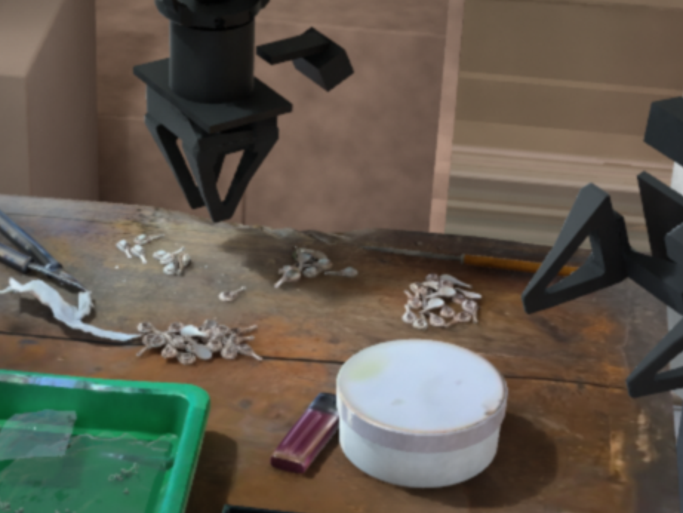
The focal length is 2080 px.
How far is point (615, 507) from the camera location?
1.25 metres

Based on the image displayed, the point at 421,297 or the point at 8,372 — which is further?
the point at 421,297

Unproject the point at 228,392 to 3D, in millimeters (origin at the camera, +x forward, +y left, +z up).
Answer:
(1339, 73, -87)

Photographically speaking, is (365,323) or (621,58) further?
(621,58)

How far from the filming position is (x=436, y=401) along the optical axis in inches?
49.78

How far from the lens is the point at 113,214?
1.53 metres

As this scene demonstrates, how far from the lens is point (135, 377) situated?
1349 millimetres

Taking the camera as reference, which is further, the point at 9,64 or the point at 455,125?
the point at 455,125

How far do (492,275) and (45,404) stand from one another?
1.169ft

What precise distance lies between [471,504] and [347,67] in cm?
35.5

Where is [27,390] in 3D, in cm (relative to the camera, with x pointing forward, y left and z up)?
(128.6, 19.4, -8.3)

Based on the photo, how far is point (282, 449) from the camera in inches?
50.05

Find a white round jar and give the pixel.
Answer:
(394, 463)

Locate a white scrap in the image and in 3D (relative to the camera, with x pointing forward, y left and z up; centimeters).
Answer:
(39, 288), at (139.7, 20.3, -2.1)

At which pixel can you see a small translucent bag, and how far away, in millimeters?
(14, 438), 1255 millimeters

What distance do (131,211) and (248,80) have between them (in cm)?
18.0

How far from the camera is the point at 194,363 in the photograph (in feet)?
4.48

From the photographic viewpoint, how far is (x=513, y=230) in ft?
8.79

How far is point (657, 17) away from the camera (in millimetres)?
2605

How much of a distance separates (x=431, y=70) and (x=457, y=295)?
1.50m
